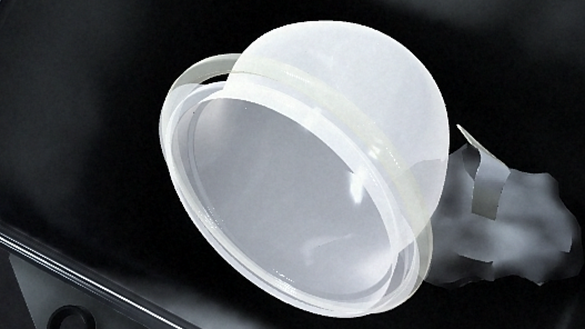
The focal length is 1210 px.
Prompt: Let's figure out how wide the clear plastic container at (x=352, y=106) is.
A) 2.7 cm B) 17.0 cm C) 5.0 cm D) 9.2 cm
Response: D) 9.2 cm

